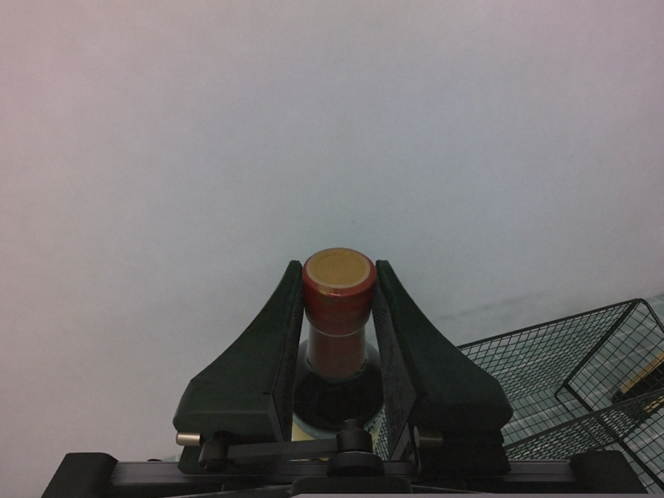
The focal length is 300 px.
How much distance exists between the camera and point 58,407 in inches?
12.15

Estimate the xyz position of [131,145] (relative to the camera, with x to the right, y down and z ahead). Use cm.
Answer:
(-13.2, -6.8, 19.6)

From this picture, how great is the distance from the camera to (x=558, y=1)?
0.232m

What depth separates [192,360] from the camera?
1.091ft

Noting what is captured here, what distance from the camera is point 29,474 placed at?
1.166 ft

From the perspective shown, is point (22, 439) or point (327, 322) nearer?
point (327, 322)

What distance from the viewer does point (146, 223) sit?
0.749 ft

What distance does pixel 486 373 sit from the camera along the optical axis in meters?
0.077

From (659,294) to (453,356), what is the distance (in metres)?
0.986

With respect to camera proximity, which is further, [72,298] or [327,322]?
[72,298]

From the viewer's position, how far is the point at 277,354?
3.37 inches

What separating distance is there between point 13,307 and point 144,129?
0.181 meters

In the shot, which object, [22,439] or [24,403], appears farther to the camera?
[22,439]

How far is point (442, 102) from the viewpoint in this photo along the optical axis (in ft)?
0.820

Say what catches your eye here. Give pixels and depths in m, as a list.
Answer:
- black wire rack (590, 410): 0.456 m

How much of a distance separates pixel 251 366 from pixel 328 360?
69 millimetres

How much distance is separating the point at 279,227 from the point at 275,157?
64mm

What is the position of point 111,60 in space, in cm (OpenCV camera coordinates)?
(-12.5, -10.7, 16.9)
